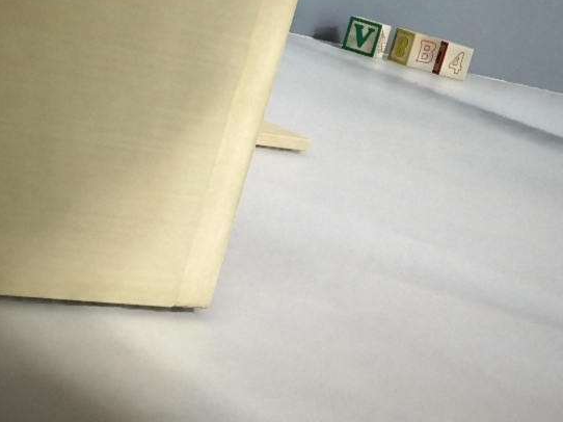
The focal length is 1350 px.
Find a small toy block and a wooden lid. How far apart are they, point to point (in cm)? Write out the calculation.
Small toy block: pixel (369, 31), depth ≈ 117.2 cm
Wooden lid: pixel (269, 136), depth ≈ 50.5 cm
Gap in the image plane ≈ 16.2 cm
Depth gap = 117.2 − 50.5 = 66.7 cm
Total distance = √(gap in the image plane² + depth gap²) = √(16.2² + 66.7²) = 68.6 cm
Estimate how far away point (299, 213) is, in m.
0.402
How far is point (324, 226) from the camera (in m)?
0.394
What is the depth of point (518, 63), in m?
1.396
